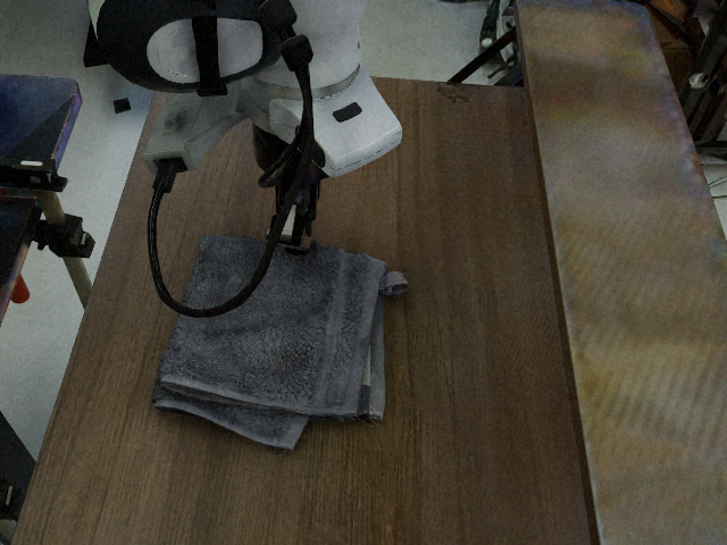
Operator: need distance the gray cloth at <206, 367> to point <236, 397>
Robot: 0.038 m
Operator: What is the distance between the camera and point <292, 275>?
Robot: 0.700 m
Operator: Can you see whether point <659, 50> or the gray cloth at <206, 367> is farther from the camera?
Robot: Point <659, 50>
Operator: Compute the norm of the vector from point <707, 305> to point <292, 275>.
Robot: 0.350 m
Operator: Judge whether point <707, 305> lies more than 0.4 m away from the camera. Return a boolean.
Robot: True
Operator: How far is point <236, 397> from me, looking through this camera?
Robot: 0.618 m
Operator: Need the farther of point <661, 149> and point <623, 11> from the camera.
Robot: Point <623, 11>
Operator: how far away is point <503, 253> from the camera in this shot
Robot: 0.764 m
